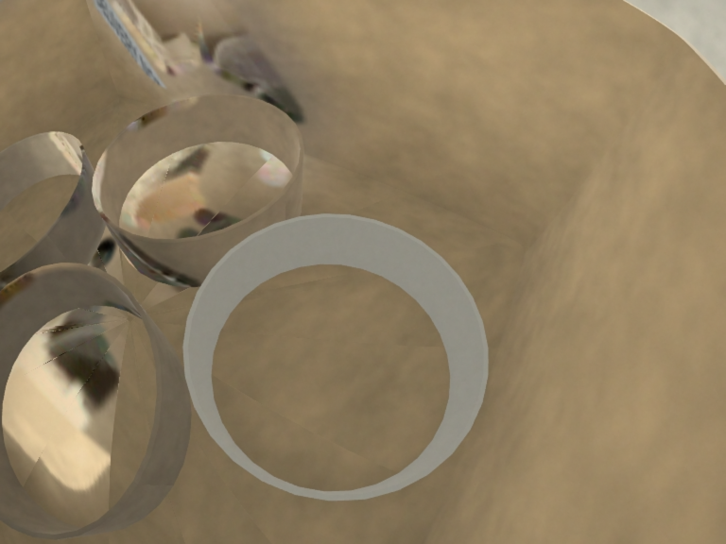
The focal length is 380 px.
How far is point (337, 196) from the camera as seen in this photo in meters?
0.164

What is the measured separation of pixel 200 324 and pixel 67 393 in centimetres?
6.4

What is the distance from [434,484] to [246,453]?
0.199 feet

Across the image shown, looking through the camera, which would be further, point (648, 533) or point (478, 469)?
point (478, 469)

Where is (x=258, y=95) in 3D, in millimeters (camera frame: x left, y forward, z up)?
(48, 155, 81)

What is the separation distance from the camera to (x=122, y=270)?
129mm

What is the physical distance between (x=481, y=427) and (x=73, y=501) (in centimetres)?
13.9

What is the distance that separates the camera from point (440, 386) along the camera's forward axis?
12.5 cm

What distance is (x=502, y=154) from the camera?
0.133m

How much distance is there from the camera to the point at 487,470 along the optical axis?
0.087m

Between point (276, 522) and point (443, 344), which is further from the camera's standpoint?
point (443, 344)

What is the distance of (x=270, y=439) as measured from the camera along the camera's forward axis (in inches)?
4.24

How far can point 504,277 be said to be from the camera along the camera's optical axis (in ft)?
0.506

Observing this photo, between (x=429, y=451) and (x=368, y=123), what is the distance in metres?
0.125

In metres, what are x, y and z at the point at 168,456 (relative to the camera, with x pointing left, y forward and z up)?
(0.053, 0.085, -0.051)

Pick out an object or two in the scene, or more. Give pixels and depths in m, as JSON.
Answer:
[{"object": "plastic ring", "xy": [428, 288], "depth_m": 0.130}]

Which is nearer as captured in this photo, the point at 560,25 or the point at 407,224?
the point at 560,25

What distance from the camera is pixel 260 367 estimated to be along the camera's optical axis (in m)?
0.120
